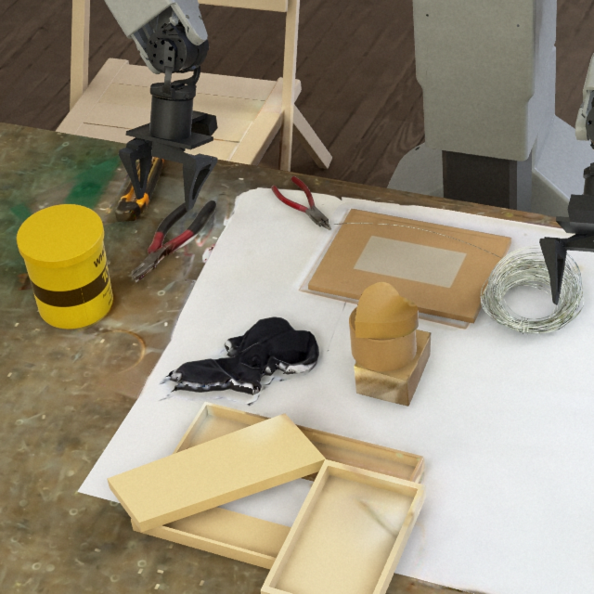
Measure the straight-line distance from the red handled needle nose pliers at (317,214) to the yellow tub at (73,308). Tell me briefly.
Answer: About 0.38 m, straight-line.
The black rag at (246,352) from the long rectangular slab at (248,462), distance? Tell me briefly.
Answer: Around 0.21 m.
Tell me if the long rectangular slab at (248,462) is farther away than the red handled needle nose pliers at (317,214). Answer yes or no.
Answer: No
